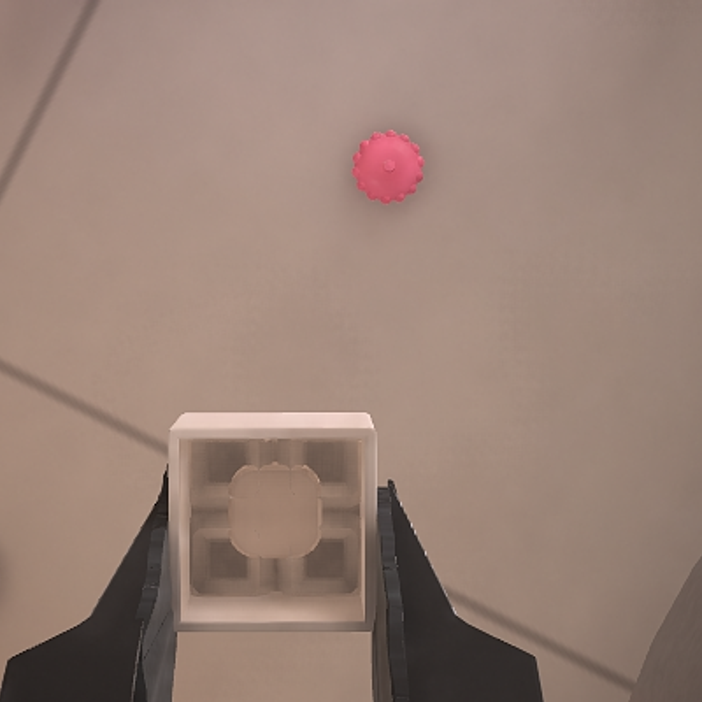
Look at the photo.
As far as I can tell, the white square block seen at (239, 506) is 5.7 in from the camera.
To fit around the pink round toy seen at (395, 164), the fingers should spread 1.0 in.
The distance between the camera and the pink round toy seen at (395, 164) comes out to 19.1 in.
